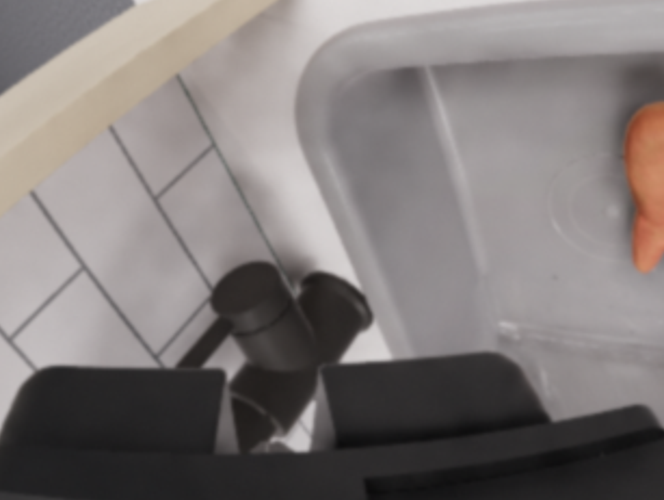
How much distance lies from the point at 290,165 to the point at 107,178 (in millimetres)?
67

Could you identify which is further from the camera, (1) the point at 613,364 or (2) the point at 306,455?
(1) the point at 613,364

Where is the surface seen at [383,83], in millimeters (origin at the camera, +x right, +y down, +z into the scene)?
(19, -60, 202)

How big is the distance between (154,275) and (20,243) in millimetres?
56

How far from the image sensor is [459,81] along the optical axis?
0.717 ft

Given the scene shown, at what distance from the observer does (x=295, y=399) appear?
21.7 centimetres

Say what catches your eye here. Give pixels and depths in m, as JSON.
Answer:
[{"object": "orange toy", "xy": [658, 195], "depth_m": 0.176}]

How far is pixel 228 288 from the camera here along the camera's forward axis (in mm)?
212

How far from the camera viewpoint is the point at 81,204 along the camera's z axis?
0.593 ft

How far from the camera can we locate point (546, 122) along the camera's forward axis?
21.0 centimetres

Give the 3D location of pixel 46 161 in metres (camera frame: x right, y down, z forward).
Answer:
(-0.053, -0.016, 0.097)

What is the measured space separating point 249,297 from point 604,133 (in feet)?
0.480

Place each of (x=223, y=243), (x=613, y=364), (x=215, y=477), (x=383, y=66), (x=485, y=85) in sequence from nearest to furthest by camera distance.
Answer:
(x=215, y=477) < (x=383, y=66) < (x=485, y=85) < (x=223, y=243) < (x=613, y=364)

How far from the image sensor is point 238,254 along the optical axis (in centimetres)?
24.3

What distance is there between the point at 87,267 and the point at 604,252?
0.700ft

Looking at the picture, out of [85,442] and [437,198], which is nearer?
[85,442]

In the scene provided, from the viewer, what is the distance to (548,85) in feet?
0.651

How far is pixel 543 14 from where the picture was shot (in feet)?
0.373
